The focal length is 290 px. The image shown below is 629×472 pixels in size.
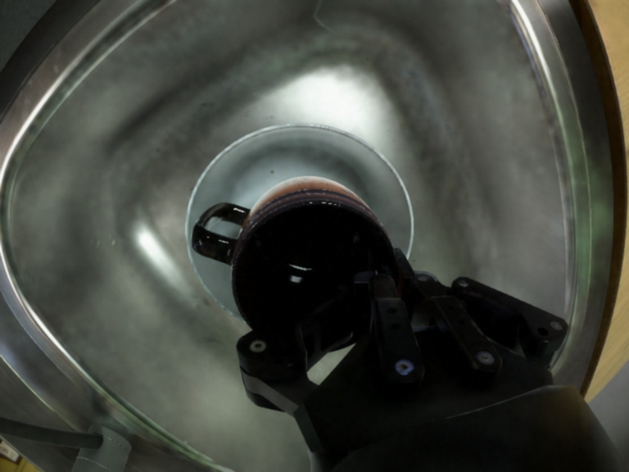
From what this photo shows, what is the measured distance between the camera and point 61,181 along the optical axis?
14.8 cm

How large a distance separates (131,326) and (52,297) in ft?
0.259

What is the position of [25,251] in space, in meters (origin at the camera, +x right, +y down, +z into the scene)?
(-0.194, 0.011, 0.123)

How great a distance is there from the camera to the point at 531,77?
111 millimetres

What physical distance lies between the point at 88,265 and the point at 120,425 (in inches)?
5.54

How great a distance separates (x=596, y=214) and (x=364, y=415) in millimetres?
224

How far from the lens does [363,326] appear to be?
0.124 meters

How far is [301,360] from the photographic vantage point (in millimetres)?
80

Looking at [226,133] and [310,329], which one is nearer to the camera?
[310,329]

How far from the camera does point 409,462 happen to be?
0.034m

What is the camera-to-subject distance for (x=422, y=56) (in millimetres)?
198

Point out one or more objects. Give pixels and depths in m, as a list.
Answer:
- faucet (78, 437): 0.128 m

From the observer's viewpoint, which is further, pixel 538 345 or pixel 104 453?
pixel 104 453

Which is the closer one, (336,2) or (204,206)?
(336,2)

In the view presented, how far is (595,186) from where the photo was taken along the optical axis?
13.3 centimetres

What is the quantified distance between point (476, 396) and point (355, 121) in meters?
0.237

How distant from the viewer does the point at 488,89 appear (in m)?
0.153

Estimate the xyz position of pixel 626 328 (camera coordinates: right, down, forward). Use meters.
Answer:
(0.443, 0.131, 0.217)
